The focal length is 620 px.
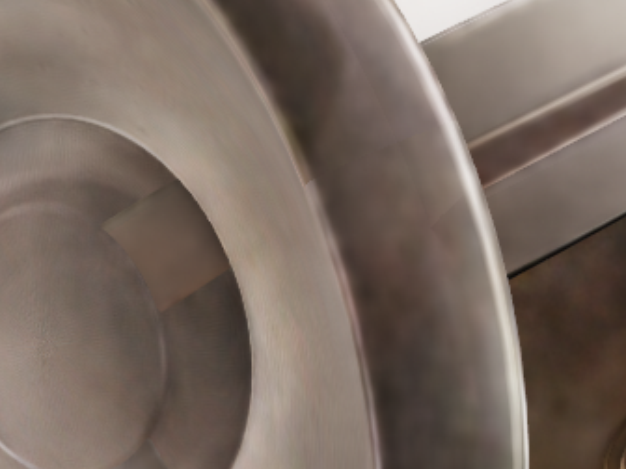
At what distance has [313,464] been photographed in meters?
0.156

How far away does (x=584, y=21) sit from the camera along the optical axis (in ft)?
0.572

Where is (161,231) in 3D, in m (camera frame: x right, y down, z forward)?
(-0.050, -0.001, 0.201)

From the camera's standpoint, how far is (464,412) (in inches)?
3.34

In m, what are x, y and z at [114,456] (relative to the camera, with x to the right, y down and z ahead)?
(-0.073, 0.078, 0.206)

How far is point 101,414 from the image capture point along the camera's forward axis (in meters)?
0.207

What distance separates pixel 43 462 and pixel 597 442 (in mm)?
321

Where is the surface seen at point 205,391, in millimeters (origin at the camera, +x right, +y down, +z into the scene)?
(-36, 51, 200)

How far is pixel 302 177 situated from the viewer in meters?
0.093

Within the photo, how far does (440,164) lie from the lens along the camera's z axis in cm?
8.5

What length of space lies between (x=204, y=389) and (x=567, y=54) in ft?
0.518

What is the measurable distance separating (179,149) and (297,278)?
6.2 cm

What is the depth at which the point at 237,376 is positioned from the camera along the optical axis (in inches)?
7.76

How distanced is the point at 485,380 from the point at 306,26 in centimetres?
5.8

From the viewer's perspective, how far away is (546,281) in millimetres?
357

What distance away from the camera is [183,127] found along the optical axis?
18.2cm
